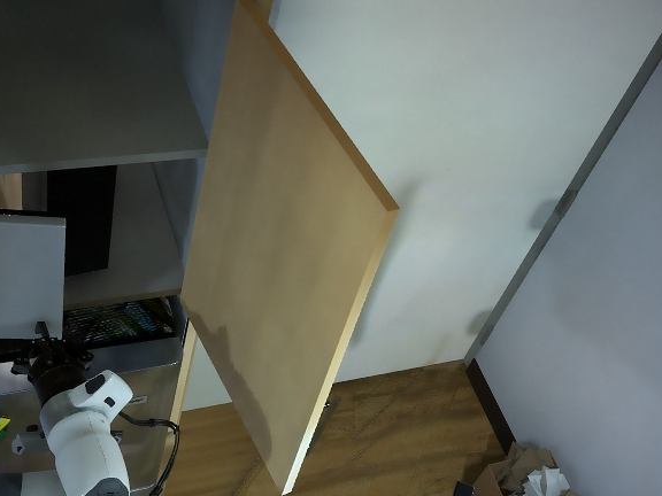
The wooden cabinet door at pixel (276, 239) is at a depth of 1.29 m.
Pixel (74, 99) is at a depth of 1.47 m.
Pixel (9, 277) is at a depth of 1.40 m.
